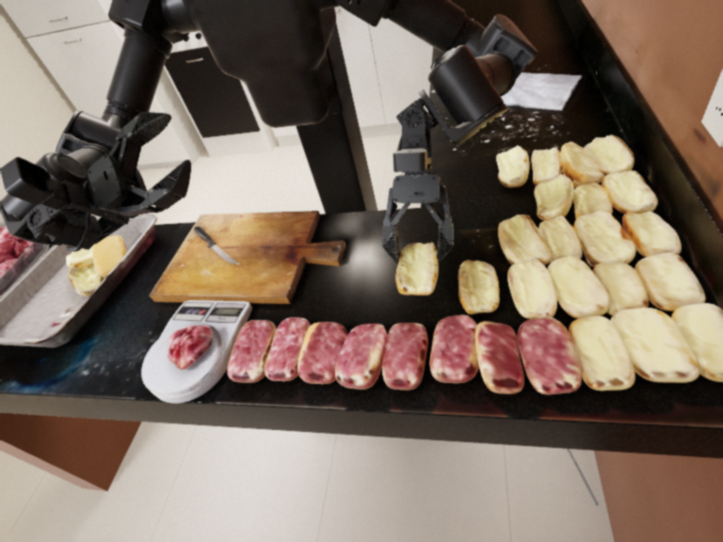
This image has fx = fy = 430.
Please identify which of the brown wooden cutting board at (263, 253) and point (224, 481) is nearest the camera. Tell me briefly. The brown wooden cutting board at (263, 253) is in front.
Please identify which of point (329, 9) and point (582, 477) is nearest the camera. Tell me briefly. Point (329, 9) is in front.
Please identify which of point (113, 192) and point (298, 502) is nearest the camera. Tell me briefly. Point (113, 192) is in front.
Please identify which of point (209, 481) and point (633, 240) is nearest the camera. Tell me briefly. Point (633, 240) is in front.
